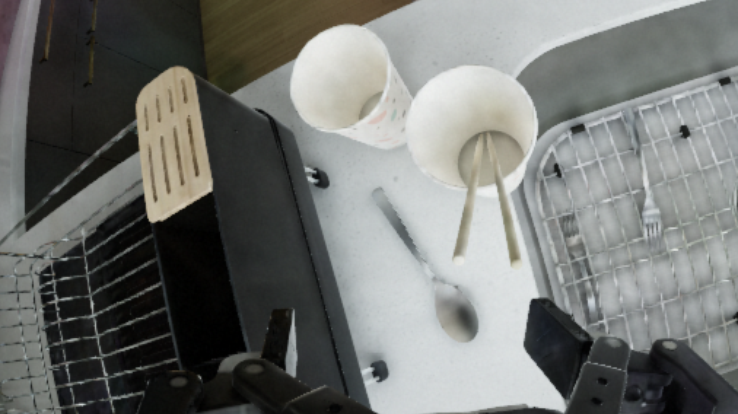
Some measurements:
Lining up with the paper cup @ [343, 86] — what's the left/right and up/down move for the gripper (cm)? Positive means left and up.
0.9, 10.0

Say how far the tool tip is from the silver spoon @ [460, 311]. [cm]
22.6

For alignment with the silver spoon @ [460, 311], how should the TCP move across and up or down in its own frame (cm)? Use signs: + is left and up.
-8.6, -8.8

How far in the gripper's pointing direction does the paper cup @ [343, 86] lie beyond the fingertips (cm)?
26.8

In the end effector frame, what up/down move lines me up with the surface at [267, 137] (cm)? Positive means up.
5.6

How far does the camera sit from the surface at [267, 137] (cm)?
36.0

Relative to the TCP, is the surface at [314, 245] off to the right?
no

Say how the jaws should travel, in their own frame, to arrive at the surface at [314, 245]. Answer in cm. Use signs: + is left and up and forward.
3.7, -2.7, 19.2

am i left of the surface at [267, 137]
no

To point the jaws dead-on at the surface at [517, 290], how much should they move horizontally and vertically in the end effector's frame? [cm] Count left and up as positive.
-13.1, -6.5

